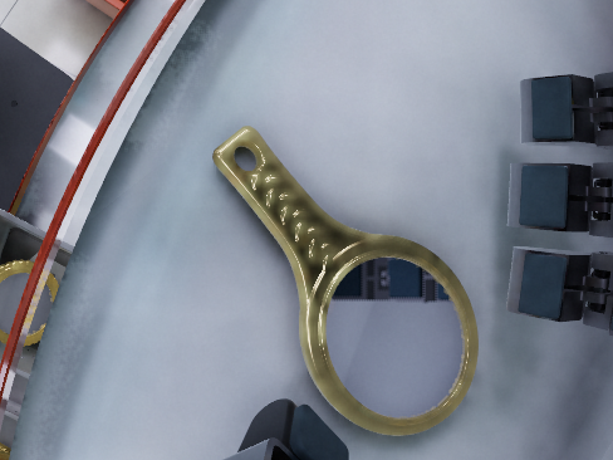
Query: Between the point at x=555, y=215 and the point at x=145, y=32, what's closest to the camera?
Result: the point at x=555, y=215
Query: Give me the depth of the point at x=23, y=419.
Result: 10.7 cm
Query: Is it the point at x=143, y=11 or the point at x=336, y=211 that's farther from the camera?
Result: the point at x=143, y=11
